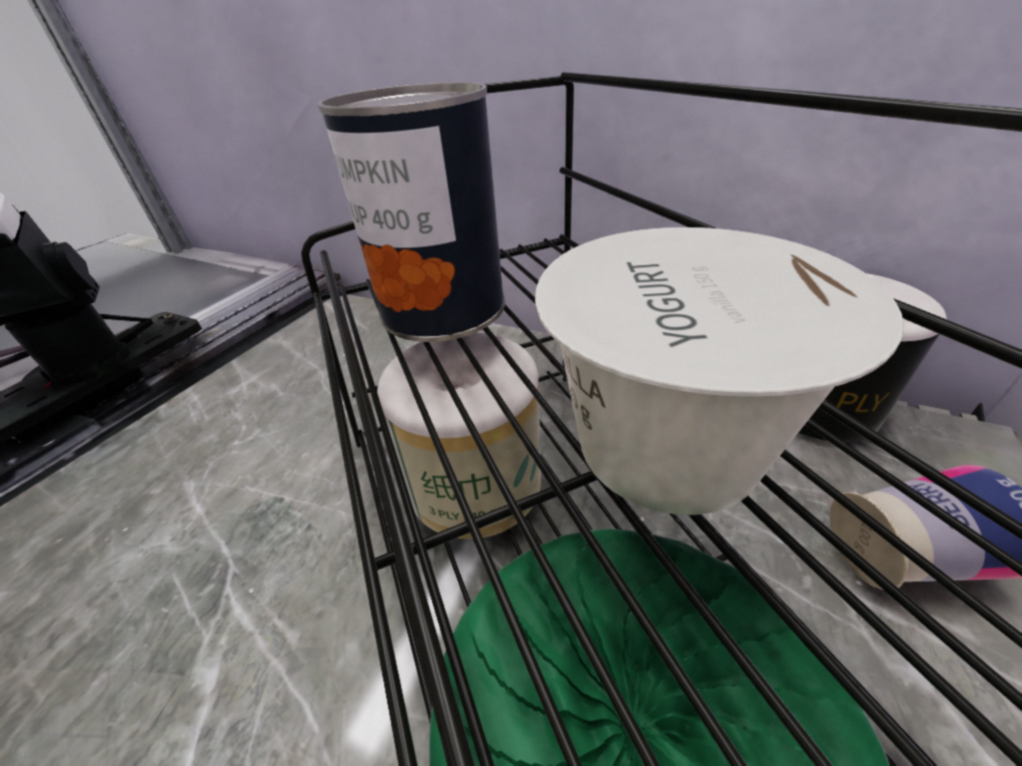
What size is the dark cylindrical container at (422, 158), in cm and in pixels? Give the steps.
Actual size ≈ 13.0 cm
Edge pixels: (401, 86), (423, 341)
Size in the image = sqrt((423 - 401)^2 + (341 - 86)^2) = 256 px
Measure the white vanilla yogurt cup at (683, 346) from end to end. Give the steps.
Actual size ≈ 9.6 cm
Edge pixels: (581, 446), (791, 241)
Size in the image = sqrt((791 - 581)^2 + (446 - 241)^2) = 293 px
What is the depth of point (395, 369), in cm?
26.2
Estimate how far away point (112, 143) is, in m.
0.658
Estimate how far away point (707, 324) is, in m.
0.114
